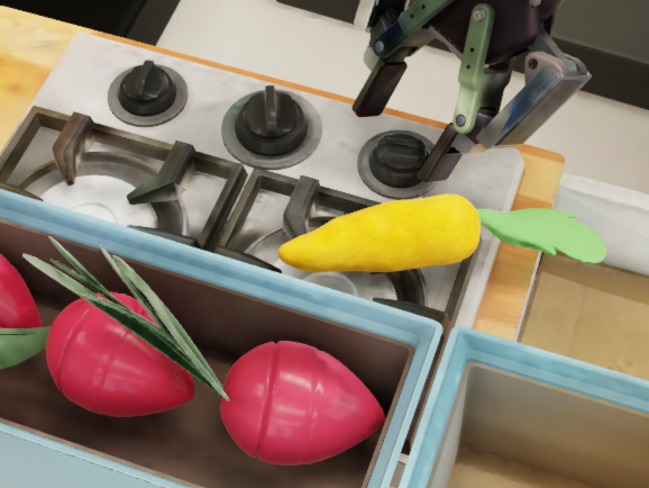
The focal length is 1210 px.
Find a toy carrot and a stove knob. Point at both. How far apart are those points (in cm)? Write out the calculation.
Toy carrot: at (347, 241), depth ≈ 62.2 cm
Stove knob: at (266, 110), depth ≈ 69.5 cm
Gap in the image plane ≈ 8.8 cm
Depth gap = 69.5 - 62.2 = 7.3 cm
Total distance = √(gap in the image plane² + depth gap²) = √(8.8² + 7.3²) = 11.4 cm
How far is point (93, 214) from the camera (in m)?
0.679
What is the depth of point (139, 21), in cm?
146.4
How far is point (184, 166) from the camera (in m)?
0.685
